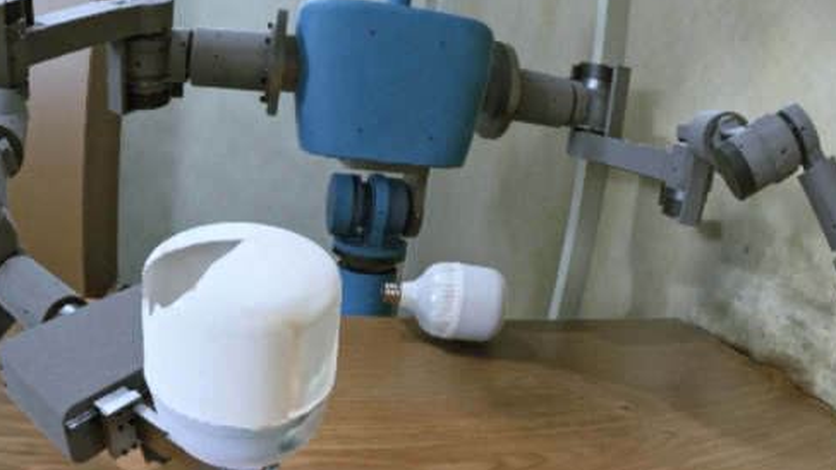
| object width the large white led bulb located at <454, 299> | 9.3 centimeters. |
| longest side of the large white led bulb located at <454, 299> | 15.5 centimeters. |
| nearest to cam (the white led bulb located at <236, 306>|the large white led bulb located at <454, 299>) | The white led bulb. |
